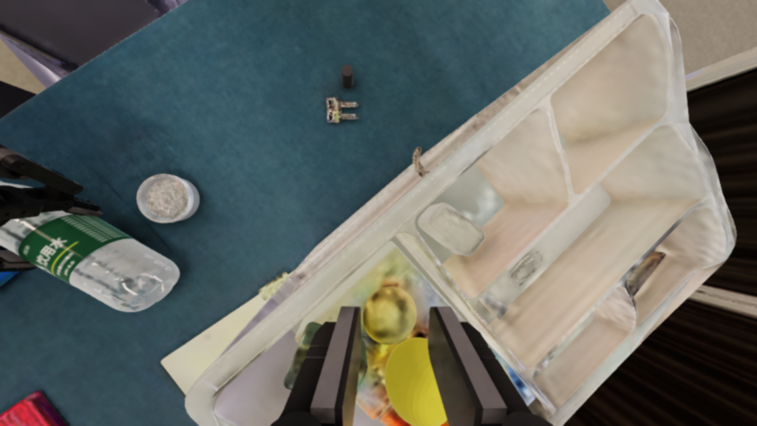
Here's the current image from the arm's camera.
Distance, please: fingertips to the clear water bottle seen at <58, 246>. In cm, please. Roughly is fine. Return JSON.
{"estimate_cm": 35}
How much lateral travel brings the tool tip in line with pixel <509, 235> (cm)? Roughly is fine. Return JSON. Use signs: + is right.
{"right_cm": 6}
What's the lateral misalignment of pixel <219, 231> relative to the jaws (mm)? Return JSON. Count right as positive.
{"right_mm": -216}
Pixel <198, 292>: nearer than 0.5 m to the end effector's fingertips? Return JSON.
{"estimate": true}
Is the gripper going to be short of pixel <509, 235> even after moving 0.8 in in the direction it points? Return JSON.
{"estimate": true}
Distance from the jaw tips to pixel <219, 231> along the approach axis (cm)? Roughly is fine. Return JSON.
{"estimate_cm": 21}
